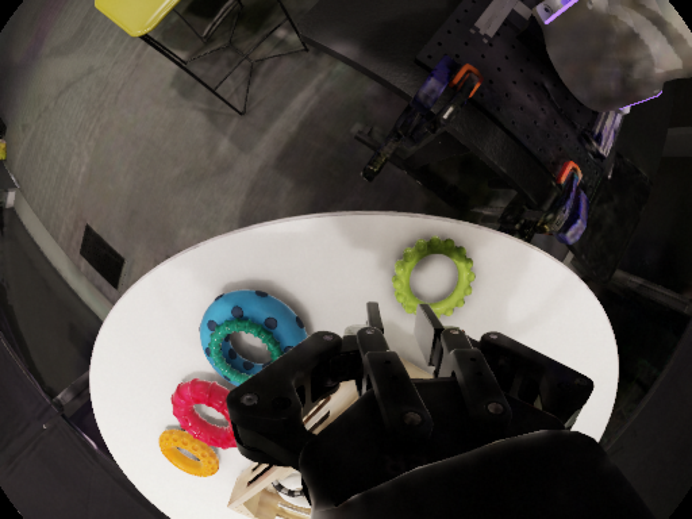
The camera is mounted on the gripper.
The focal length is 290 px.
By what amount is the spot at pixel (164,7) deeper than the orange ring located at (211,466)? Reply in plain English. Depth difference is 15.0 cm.
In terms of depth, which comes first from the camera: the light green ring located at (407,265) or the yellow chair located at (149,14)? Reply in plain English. The light green ring.
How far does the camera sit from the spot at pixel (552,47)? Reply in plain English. I'd say 20.0 cm.
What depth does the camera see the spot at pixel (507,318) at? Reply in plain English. It's 23.4 cm away.
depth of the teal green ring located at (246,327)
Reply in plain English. Depth: 19.6 cm.
